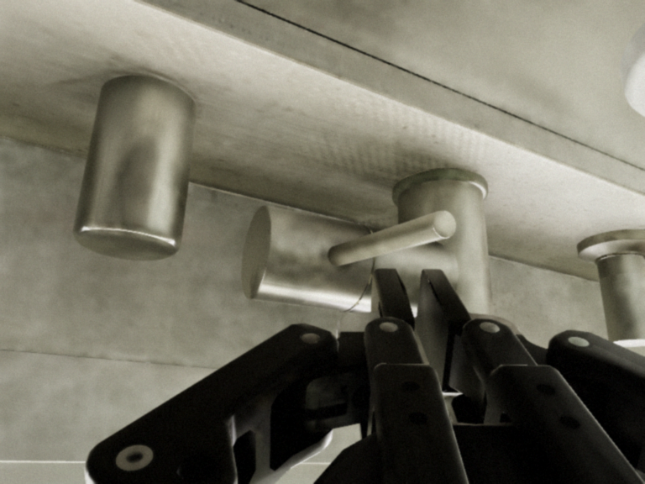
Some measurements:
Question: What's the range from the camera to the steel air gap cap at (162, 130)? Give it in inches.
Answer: 8.5 inches

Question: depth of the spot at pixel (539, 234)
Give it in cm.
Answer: 37.3 centimetres

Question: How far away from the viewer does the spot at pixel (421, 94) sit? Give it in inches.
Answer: 9.4 inches

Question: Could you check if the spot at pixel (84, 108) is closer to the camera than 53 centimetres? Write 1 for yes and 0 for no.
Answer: 1

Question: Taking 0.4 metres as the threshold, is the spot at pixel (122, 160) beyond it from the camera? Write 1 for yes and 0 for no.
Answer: 0

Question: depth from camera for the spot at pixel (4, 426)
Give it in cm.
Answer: 23.6 centimetres

